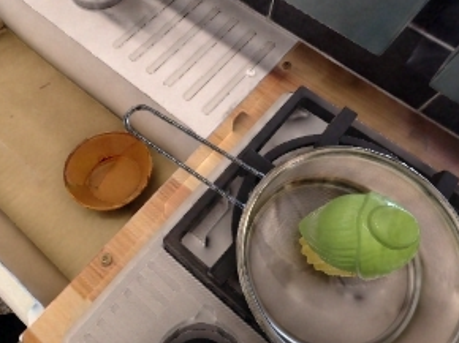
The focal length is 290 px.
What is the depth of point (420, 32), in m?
0.173
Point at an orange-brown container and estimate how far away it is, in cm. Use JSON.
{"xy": [95, 165], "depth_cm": 29.4}
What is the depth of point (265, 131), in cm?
18.1
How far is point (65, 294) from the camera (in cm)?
17.0
